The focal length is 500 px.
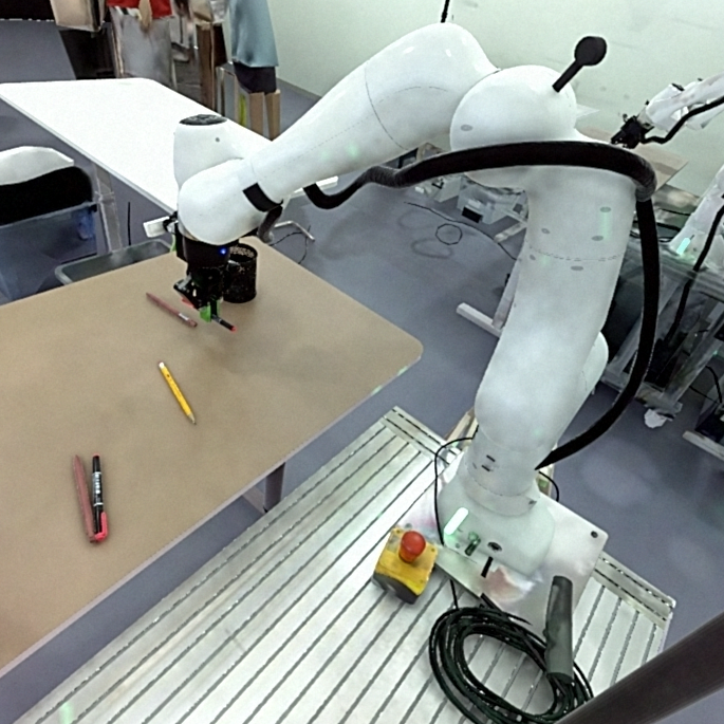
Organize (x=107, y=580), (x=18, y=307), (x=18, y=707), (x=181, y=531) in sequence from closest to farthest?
(x=107, y=580)
(x=181, y=531)
(x=18, y=307)
(x=18, y=707)

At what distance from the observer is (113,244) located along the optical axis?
232.2 cm

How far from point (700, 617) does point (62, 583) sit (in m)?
1.919

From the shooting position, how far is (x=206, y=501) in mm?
706

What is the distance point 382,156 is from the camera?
596mm

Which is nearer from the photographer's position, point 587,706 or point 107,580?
point 587,706

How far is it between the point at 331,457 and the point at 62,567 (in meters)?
1.322

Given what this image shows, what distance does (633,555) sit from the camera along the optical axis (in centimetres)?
179.8

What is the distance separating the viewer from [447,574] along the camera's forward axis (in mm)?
801

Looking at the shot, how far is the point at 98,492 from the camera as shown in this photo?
680 millimetres

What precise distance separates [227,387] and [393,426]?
0.357m

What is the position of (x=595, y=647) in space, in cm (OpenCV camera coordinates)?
(36.1, 44.1, 77.0)

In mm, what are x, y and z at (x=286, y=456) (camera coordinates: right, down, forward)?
(-118, 148, 792)

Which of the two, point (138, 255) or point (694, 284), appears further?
point (138, 255)

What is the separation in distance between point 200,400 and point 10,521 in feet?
0.972

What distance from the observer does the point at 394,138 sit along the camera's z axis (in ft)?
1.861

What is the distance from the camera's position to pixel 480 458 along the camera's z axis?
75.1 cm
